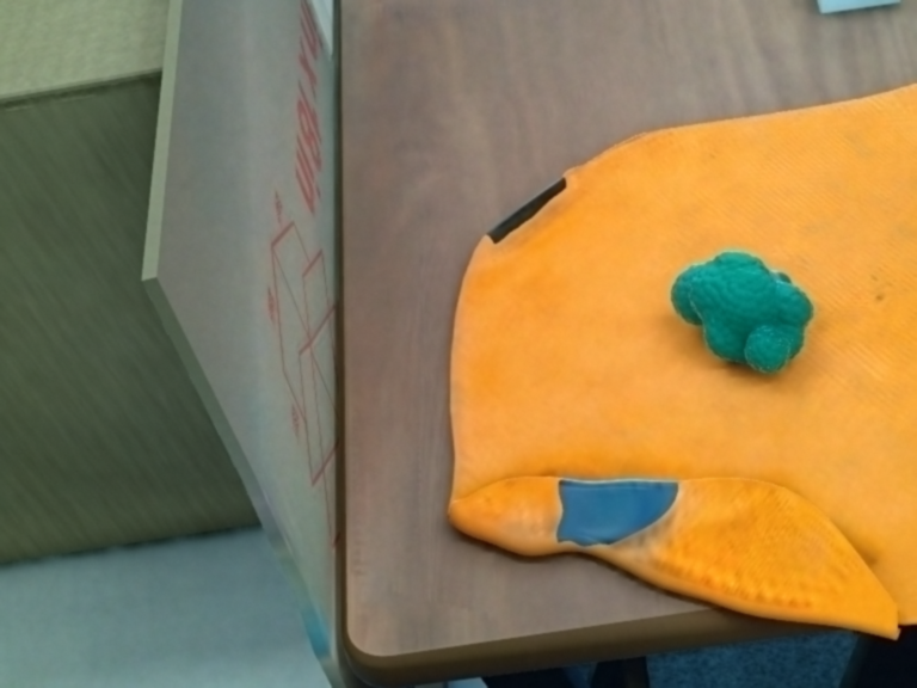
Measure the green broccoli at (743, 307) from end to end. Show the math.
Real size ≈ 4.8 cm
Endpoints: (703, 263), (791, 358)
Apparent size = sqrt((791 - 703)^2 + (358 - 263)^2) = 129 px
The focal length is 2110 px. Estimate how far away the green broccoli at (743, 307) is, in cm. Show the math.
Distance = focal length * real size / apparent size = 2110 * 4.8 / 129 = 78.5 cm
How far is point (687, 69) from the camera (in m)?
0.95
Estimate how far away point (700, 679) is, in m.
1.69
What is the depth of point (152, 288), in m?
0.64
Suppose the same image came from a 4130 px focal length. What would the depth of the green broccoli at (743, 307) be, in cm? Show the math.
Distance = focal length * real size / apparent size = 4130 * 4.8 / 129 = 153.7 cm
